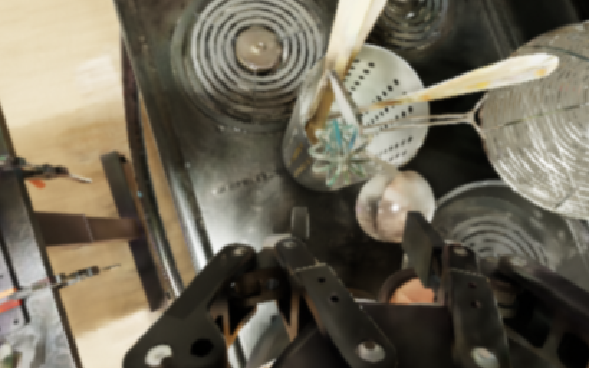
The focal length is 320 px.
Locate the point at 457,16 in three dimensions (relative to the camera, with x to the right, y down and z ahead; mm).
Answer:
(265, -270, 514)

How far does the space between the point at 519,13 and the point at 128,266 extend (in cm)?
140.1

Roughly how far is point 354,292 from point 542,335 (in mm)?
339

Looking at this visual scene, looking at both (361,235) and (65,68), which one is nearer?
(361,235)

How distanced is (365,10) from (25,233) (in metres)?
0.611

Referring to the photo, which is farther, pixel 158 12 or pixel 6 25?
pixel 6 25

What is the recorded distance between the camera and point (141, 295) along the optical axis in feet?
4.114

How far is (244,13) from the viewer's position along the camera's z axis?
1.513ft

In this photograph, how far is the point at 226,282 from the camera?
10.0 cm

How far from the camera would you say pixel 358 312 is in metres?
0.082

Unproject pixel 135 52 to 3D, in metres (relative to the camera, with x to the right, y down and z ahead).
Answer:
(-0.219, -0.182, 0.443)

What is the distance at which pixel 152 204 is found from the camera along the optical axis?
493mm

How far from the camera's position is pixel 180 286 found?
48.2 centimetres

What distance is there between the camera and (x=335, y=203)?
1.483ft

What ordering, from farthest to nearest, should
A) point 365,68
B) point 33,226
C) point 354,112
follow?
point 33,226 → point 365,68 → point 354,112

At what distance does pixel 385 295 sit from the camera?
0.292m

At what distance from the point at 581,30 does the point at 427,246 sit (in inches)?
8.95

